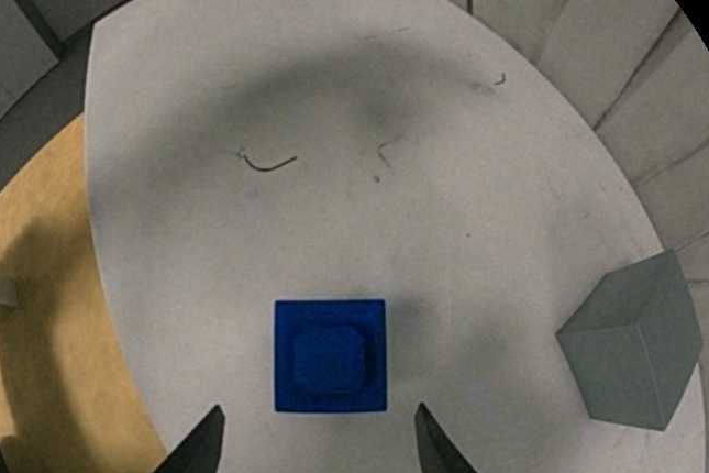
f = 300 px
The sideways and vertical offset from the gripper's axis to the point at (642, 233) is 35cm right and 3cm up.
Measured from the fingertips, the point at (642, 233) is 37cm away.
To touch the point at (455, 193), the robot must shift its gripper 10cm right, 5cm up and 15cm forward.
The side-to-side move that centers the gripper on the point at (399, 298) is 5cm right.
